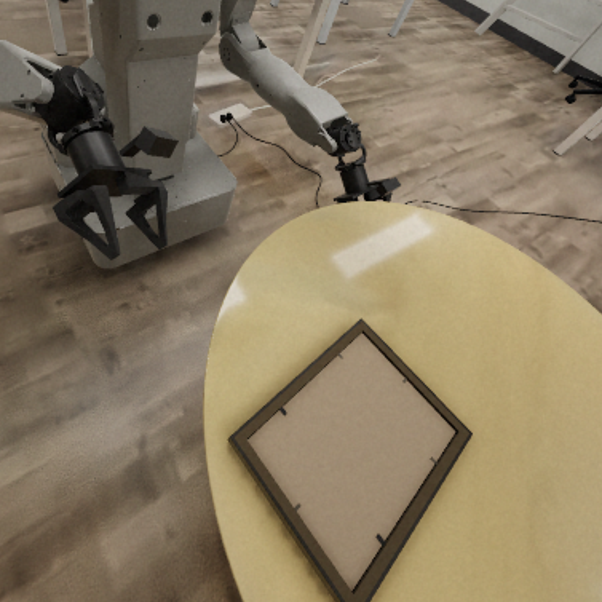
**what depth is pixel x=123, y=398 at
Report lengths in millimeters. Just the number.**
994

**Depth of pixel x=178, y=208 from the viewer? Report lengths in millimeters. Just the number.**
1018

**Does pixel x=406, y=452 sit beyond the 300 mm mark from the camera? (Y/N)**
Y

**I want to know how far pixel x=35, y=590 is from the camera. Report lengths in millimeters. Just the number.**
799

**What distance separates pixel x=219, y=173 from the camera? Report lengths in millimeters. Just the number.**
1138

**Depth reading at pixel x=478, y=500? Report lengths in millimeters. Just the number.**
435

